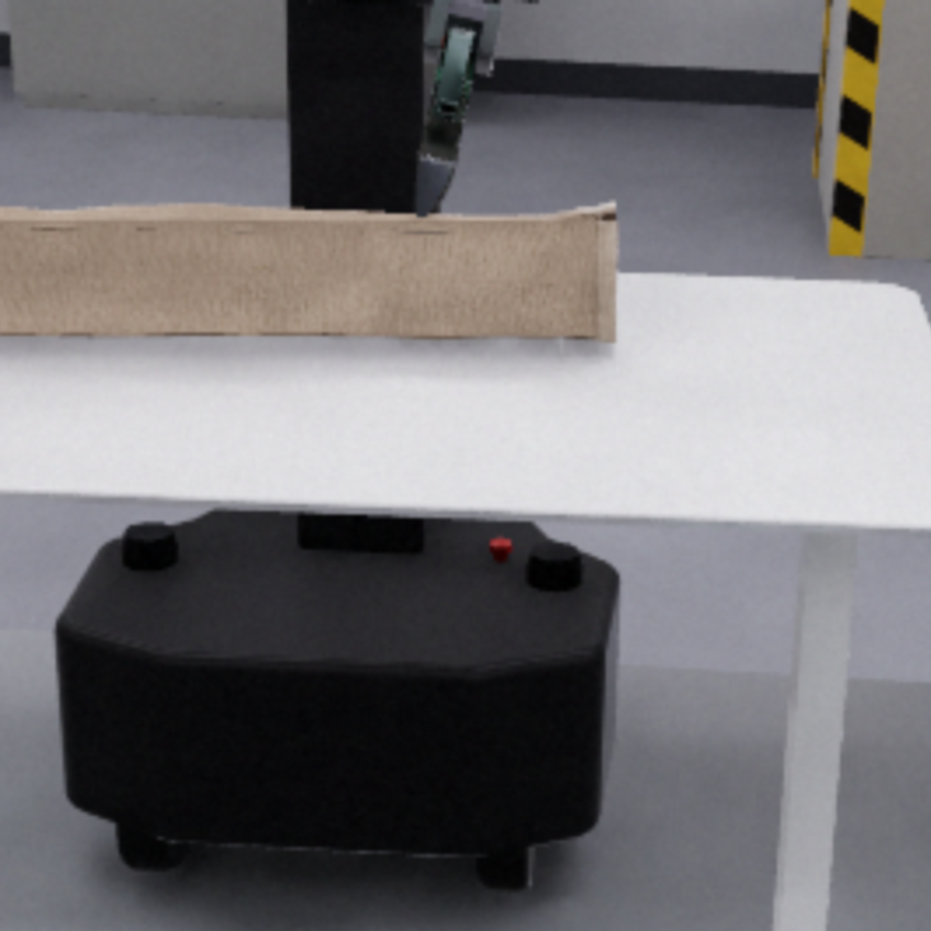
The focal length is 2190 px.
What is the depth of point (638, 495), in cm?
149.9
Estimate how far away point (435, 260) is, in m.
1.743
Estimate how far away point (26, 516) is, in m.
3.413
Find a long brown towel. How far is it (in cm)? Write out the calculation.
Position in the image: (40, 285)
Opposite edges: (167, 335), (168, 203)
Size in pixels = √((168 − 167)² + (335 − 203)²) = 132 px
True size ≈ 10.5 cm
Distance = focal length × true size / size in pixels = 2190 × 10.5 / 132 = 174.2 cm
